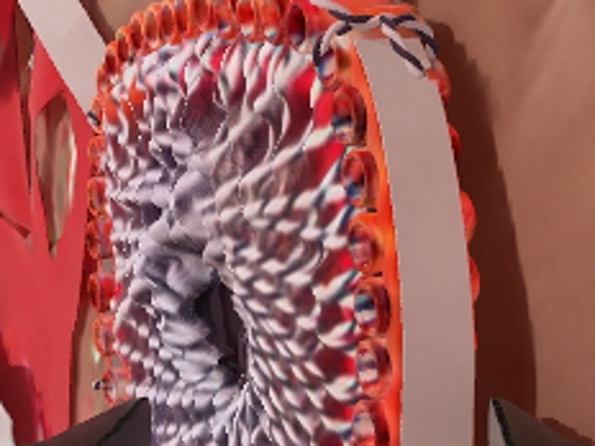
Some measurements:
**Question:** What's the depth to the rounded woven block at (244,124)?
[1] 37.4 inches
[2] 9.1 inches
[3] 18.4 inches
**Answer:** [2]

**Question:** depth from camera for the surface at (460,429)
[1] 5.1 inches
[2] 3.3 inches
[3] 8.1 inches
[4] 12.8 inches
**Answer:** [3]

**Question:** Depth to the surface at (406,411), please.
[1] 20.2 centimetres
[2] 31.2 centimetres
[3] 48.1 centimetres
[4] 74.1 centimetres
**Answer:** [1]

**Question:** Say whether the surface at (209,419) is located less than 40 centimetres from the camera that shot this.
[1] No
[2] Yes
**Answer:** [2]

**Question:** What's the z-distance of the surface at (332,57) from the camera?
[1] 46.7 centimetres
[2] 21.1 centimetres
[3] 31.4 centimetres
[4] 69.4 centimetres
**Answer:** [2]

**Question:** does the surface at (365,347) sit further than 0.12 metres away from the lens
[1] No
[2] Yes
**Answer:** [2]

